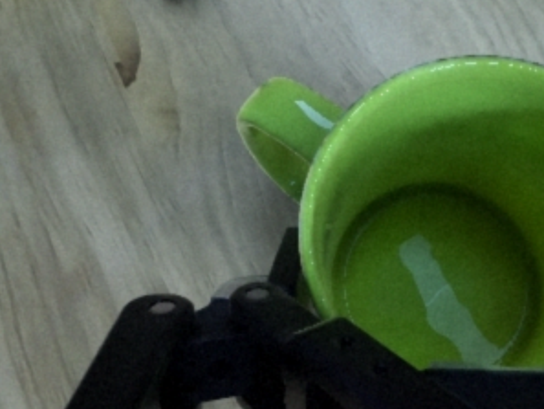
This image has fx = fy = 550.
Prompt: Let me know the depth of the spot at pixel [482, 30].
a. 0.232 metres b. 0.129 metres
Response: a. 0.232 metres

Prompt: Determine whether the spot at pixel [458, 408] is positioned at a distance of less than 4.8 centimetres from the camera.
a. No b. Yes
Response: a. No

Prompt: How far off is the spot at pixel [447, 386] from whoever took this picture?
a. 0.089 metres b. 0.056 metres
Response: a. 0.089 metres

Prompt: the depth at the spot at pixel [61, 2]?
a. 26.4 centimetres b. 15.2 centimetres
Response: a. 26.4 centimetres

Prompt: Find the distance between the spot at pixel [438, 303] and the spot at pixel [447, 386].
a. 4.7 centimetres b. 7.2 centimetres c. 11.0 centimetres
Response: c. 11.0 centimetres

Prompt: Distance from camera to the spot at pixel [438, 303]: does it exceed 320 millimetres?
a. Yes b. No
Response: b. No

